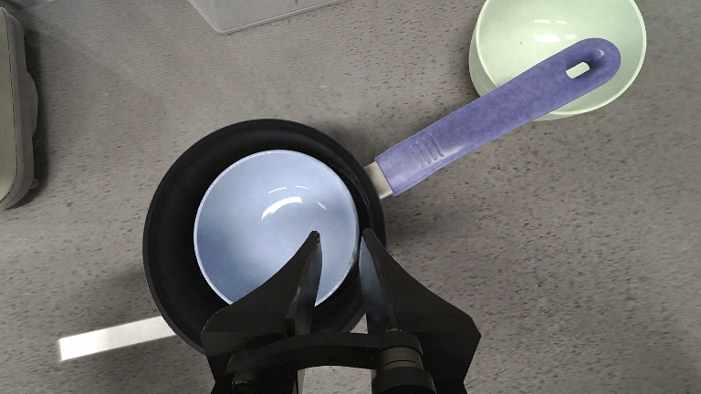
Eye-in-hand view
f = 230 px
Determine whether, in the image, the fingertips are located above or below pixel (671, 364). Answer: Above
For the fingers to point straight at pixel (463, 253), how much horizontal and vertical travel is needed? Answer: Right by 0.119 m; down by 0.075 m
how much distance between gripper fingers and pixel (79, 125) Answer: Around 0.351 m
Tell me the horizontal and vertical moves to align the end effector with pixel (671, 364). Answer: Right by 0.302 m; down by 0.156 m
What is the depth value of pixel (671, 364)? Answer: Around 0.212 m
